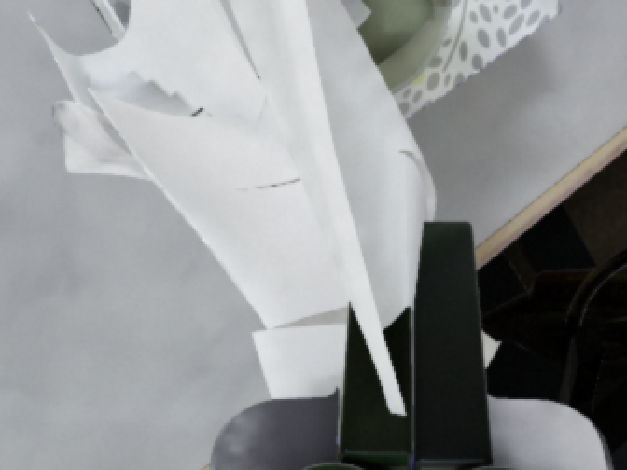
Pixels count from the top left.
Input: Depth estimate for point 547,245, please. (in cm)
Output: 119.0 cm
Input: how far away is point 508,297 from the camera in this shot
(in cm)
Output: 102.5 cm
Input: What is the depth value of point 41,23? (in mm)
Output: 352 mm
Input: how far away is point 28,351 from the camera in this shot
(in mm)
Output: 382 mm
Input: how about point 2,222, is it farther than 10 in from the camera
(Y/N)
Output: Y
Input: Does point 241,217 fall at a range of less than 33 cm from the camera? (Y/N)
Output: Y
